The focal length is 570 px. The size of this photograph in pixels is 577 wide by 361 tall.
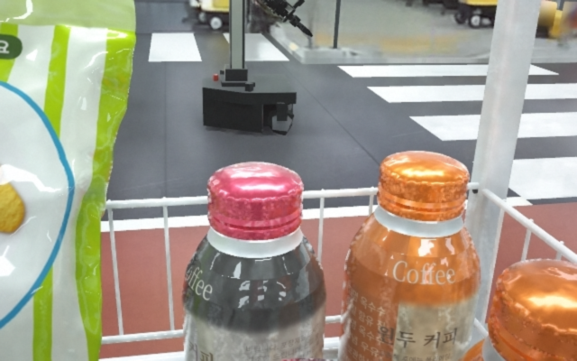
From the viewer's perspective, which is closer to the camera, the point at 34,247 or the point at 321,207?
the point at 34,247

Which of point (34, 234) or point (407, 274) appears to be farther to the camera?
point (407, 274)

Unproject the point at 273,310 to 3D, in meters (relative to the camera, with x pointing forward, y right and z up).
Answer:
(0.214, -0.006, -0.049)

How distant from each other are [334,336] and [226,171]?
64.64 inches

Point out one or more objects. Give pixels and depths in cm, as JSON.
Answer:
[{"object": "orange bottle", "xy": [424, 236], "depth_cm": 23.6}]

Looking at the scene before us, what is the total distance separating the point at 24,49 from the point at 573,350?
0.226 meters

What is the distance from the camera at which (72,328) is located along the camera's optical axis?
8.64 inches

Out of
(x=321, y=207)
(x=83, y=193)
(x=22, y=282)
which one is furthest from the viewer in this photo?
(x=321, y=207)

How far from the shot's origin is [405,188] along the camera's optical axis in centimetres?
23.2

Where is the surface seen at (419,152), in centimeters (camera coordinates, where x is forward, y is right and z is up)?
(25.0, 5.8, 1.2)

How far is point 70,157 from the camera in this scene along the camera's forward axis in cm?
22.3

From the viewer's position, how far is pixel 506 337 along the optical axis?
15.2 centimetres

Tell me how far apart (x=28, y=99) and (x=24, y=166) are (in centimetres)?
2.7

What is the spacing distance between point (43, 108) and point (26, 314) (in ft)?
0.255

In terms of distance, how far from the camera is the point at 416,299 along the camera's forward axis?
234 millimetres

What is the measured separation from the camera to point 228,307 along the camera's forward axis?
214mm

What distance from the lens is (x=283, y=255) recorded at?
0.219 metres

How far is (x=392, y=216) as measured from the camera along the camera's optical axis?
0.240 metres
